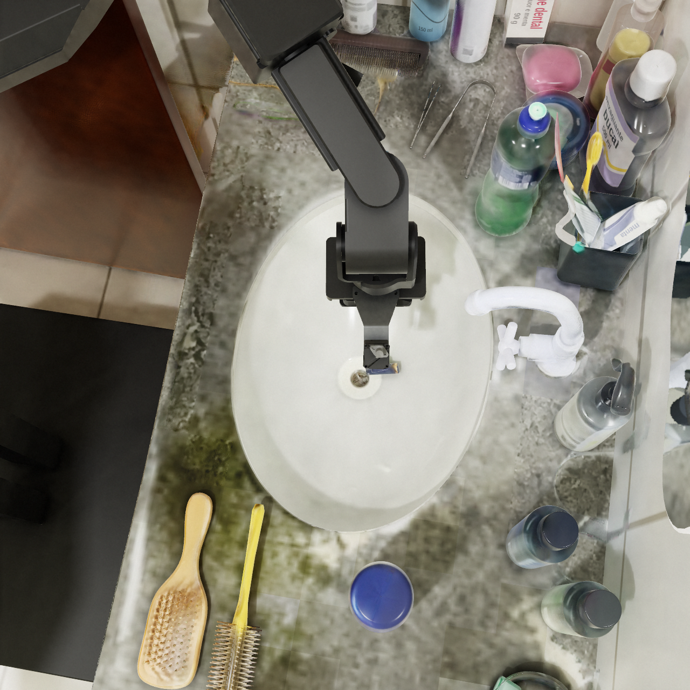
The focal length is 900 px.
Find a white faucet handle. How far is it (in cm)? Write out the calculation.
Location: (505, 346)
Edge pixels: (507, 367), (508, 323)
Size in pixels = √((508 − 507)² + (367 − 323)²) = 44 px
Actual size ≈ 4.4 cm
Distance from the camera = focal length × actual size ÷ size in pixels = 900 × 4.4 ÷ 44 = 90.0 cm
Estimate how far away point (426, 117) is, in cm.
102.7
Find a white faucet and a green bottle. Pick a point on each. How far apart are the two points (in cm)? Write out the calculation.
White faucet: at (547, 347), depth ≈ 89.0 cm
Green bottle: at (512, 207), depth ≈ 91.0 cm
Gap in the image plane ≈ 14.6 cm
Depth gap = 91.0 − 89.0 = 2.0 cm
Total distance = √(gap in the image plane² + depth gap²) = √(14.6² + 2.0²) = 14.7 cm
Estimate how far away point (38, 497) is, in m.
1.492
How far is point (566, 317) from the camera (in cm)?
78.5
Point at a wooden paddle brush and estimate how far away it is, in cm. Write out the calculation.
Location: (177, 615)
Edge pixels: (162, 688), (201, 492)
Size in pixels = √((201 − 162)² + (688 − 492)²) = 200 px
Actual size ≈ 18.6 cm
Distance from the camera = focal length × actual size ÷ size in pixels = 900 × 18.6 ÷ 200 = 83.7 cm
